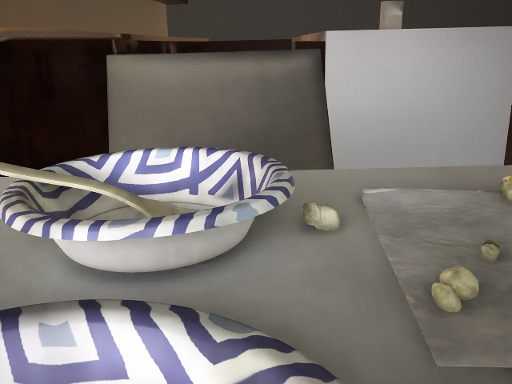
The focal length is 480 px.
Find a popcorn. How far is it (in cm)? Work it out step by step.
Location: (466, 286)
Endpoints: (437, 305), (470, 272)
Apparent size = √((470 - 437)² + (305 - 272)²) = 47 px
Actual size ≈ 1.9 cm
Depth = focal length × actual size / apparent size = 480 × 1.9 / 47 = 19.4 cm
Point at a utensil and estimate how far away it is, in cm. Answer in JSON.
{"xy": [139, 205], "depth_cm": 26.7}
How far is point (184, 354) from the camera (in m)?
0.121
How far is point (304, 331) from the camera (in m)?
0.180
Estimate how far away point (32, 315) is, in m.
0.129
